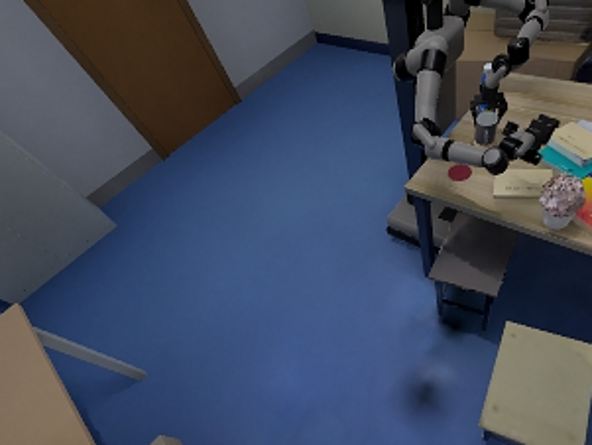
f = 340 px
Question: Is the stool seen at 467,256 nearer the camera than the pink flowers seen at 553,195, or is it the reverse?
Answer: pink flowers

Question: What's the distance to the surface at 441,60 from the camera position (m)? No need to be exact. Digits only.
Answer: 1.1

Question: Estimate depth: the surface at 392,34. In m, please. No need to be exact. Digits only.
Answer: 1.4

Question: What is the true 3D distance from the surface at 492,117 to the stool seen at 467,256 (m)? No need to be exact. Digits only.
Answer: 0.6

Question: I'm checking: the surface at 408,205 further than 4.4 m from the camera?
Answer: No

